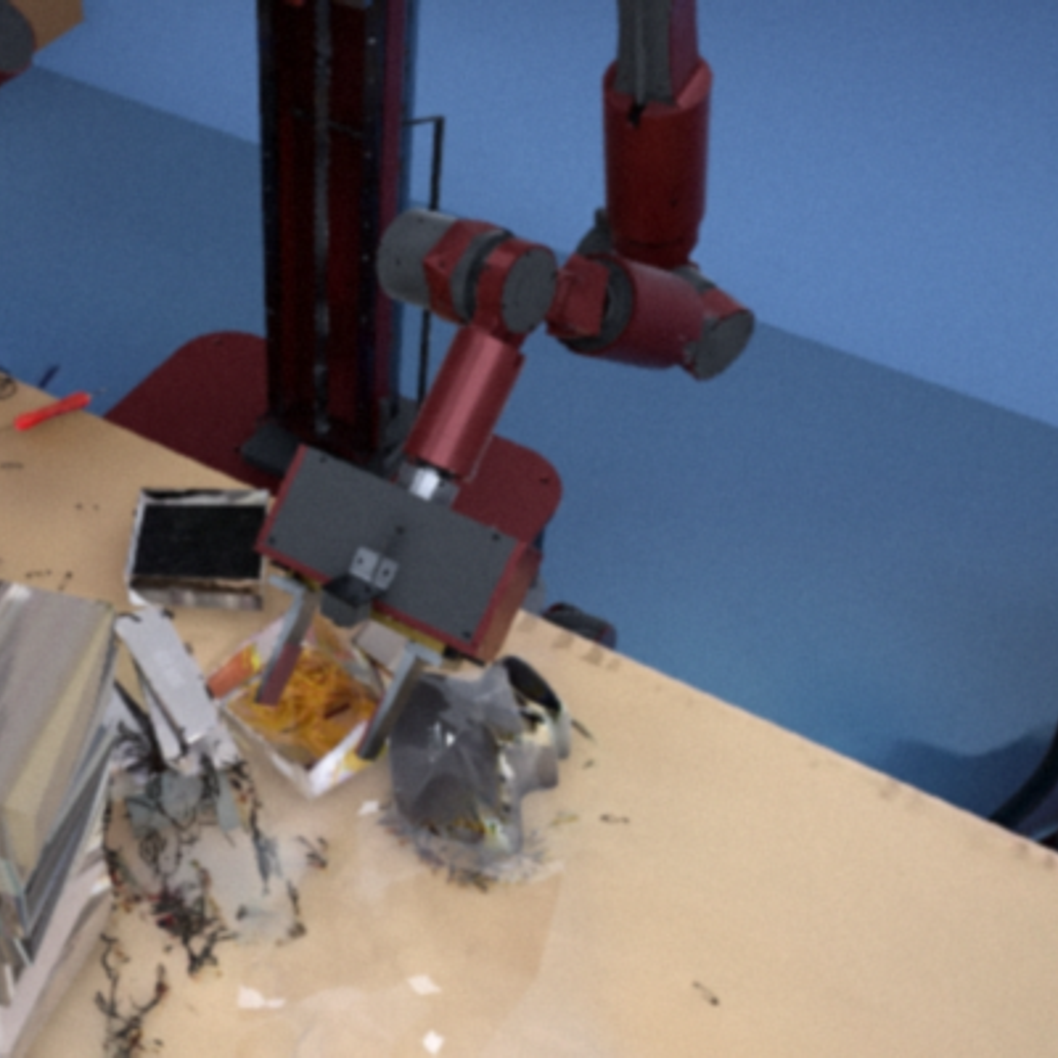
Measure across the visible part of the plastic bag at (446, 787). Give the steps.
Actual size ≈ 8.2 cm
Endpoints: (423, 827), (487, 719)
Size in pixels = √((487 − 423)² + (827 − 719)²) = 126 px
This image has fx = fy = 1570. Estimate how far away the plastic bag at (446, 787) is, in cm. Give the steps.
Depth = focal length × actual size / size in pixels = 1570 × 8.2 / 126 = 102.2 cm
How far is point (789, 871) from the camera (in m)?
1.002
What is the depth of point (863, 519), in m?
2.269
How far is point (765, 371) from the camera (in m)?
2.503
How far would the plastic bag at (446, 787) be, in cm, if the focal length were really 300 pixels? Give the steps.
Depth = focal length × actual size / size in pixels = 300 × 8.2 / 126 = 19.5 cm
